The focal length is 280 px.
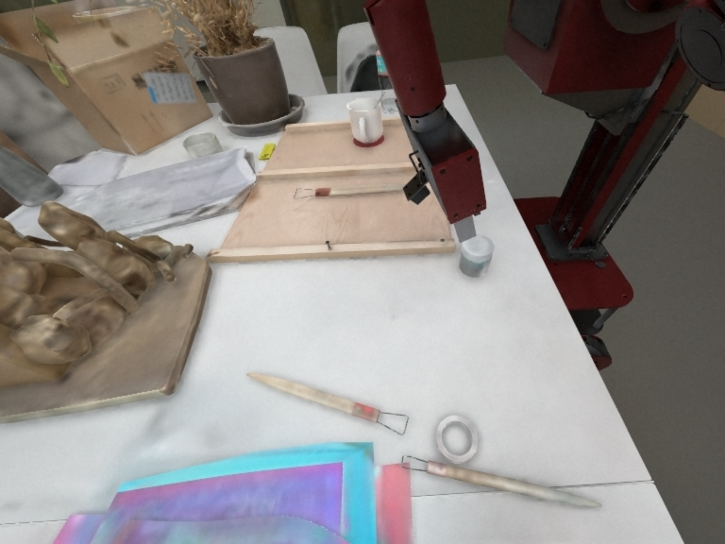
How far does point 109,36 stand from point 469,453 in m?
1.20

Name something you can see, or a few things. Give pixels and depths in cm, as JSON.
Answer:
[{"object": "brown sculpted model", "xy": [8, 344], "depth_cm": 38.8}, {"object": "paper sheets", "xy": [123, 208], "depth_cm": 70.6}, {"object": "potted dried plant", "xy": [242, 96], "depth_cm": 83.9}]

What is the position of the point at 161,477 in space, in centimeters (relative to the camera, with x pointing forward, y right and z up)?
(34.3, -20.9, -22.2)

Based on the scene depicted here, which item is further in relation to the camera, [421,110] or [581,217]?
[581,217]

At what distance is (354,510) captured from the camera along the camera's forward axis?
0.28 meters

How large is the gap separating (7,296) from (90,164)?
69.9 centimetres

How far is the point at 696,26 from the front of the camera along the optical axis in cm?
20.1

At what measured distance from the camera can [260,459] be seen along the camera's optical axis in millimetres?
332

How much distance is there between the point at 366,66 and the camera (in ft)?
4.49

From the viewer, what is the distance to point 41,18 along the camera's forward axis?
0.84 metres

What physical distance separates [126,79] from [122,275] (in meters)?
0.72

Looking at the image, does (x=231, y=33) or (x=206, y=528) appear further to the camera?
(x=231, y=33)

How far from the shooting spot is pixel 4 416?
412mm

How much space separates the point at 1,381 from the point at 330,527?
17.81 inches

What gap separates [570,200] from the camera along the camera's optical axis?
0.81m

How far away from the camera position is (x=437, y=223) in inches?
20.97

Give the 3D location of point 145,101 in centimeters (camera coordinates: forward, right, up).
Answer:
(90.9, -59.5, 49.0)

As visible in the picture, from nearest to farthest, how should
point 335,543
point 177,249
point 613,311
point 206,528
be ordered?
point 335,543, point 206,528, point 177,249, point 613,311
